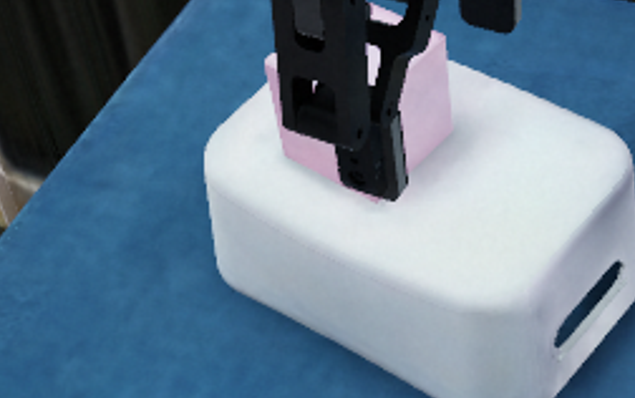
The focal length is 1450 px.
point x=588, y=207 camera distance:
75.9 cm
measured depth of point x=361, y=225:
77.0 cm
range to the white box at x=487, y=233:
75.5 cm
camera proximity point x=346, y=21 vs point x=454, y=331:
Point x=346, y=21
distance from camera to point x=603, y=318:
80.6 cm
